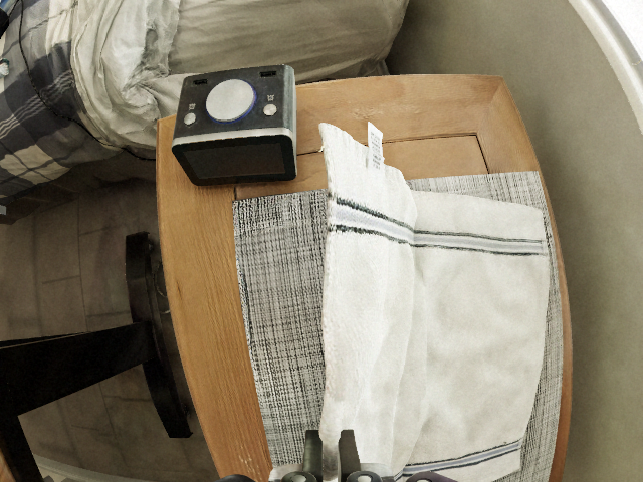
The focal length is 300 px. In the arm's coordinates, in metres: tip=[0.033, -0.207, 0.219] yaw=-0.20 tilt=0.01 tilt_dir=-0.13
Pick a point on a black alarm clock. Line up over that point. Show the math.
Black alarm clock: at (223, 116)
Going straight down, the gripper lands at: (323, 368)
Gap right in the image: about -0.075 m
Gap up in the image: about 0.199 m
Image right, in the arm's axes = (cos(yaw), sin(yaw)) = (cos(-0.20), sin(-0.20)) = (0.980, -0.199)
Image up, in the arm's axes = (-sin(yaw), cos(yaw)) = (0.199, 0.980)
Move = gap right * image right + gap up * image up = -0.075 * (0.980, -0.199) + 0.199 * (0.199, 0.980) = (-0.034, 0.210) m
Target = tip + move = (0.033, -0.207) + (-0.034, 0.210) = (-0.001, 0.003) m
Length of the move = sqrt((-0.034)^2 + 0.210^2) = 0.213 m
Lined up before moving (within 0.02 m)? 0.213 >= 0.02, so no
